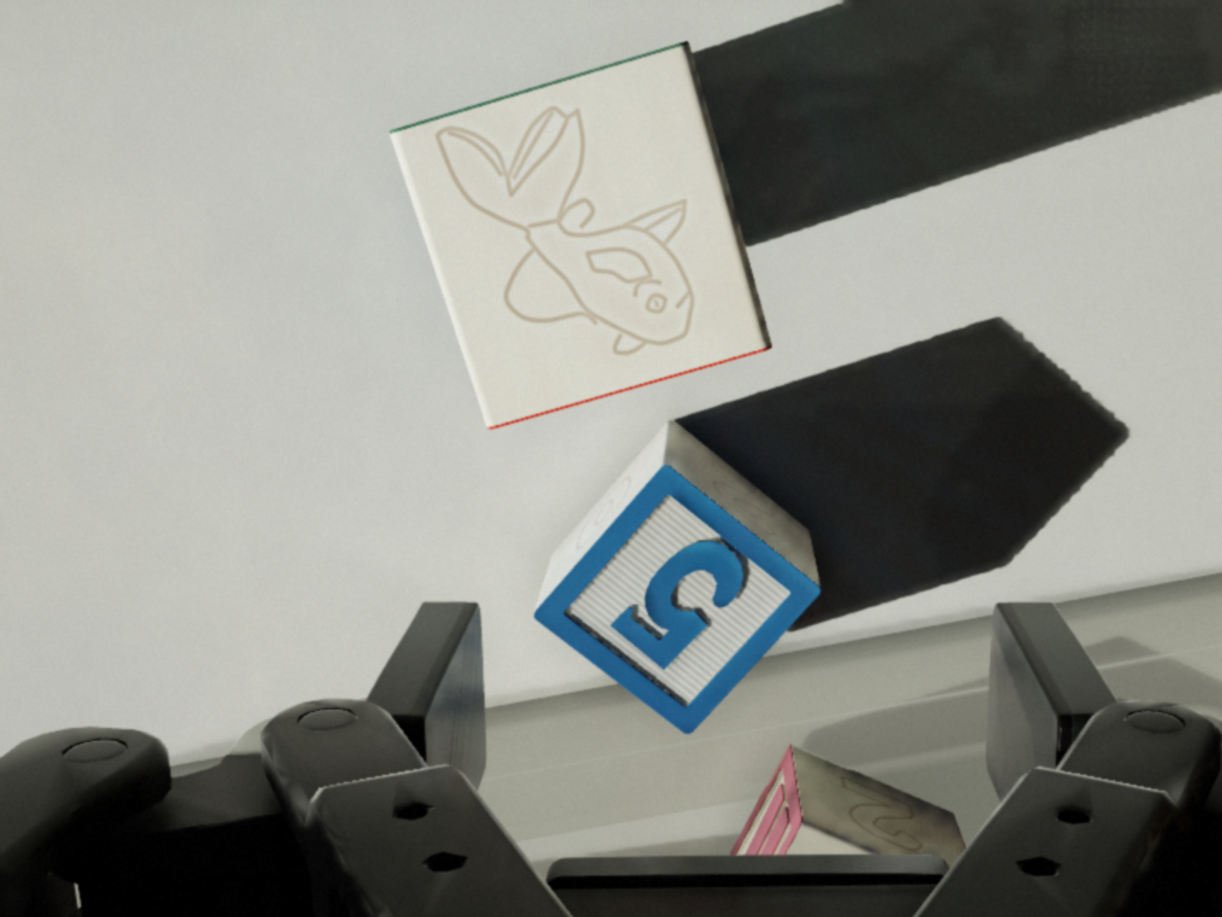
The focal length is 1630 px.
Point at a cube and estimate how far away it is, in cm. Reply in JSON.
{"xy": [598, 260], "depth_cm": 15.9}
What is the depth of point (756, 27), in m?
0.239
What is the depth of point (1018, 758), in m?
0.175
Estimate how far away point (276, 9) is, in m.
0.237
